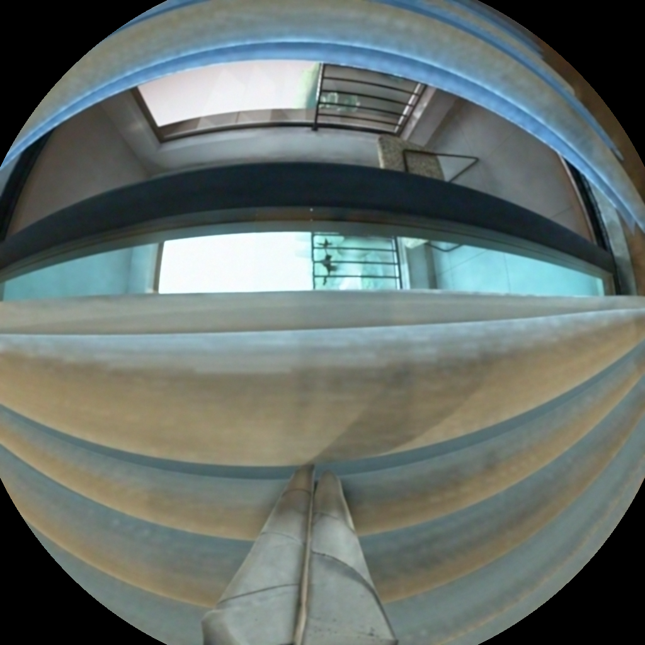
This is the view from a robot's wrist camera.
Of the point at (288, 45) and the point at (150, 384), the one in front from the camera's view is the point at (150, 384).
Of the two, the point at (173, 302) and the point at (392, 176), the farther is the point at (392, 176).
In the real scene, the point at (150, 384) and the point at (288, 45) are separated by 401 mm, point to point.
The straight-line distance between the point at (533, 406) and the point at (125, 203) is 541 mm.
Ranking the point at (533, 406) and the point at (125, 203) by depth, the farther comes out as the point at (125, 203).
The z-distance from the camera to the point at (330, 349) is 94 mm.
